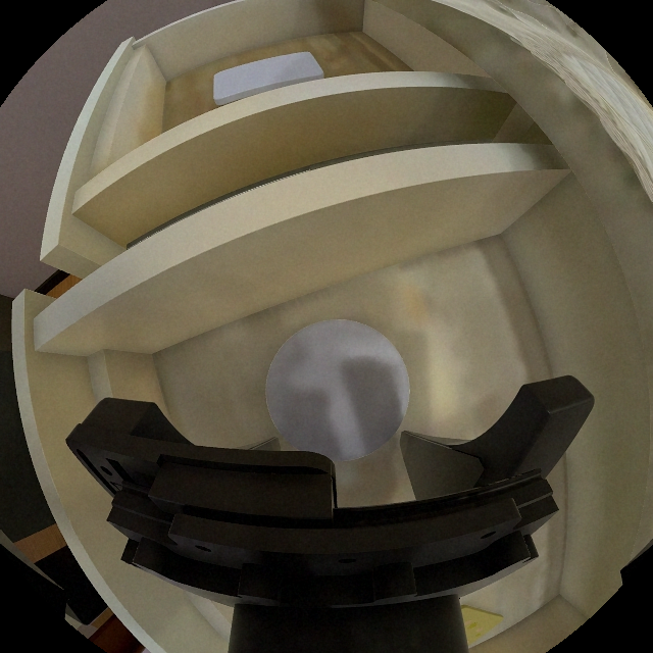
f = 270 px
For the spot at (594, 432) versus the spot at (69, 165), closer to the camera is the spot at (69, 165).
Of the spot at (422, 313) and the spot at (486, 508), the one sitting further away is the spot at (422, 313).
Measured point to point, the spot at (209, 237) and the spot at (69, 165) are 5.1 in apart.
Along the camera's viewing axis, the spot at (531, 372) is 6.4 in out.
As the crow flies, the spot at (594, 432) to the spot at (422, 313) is 6.6 in.
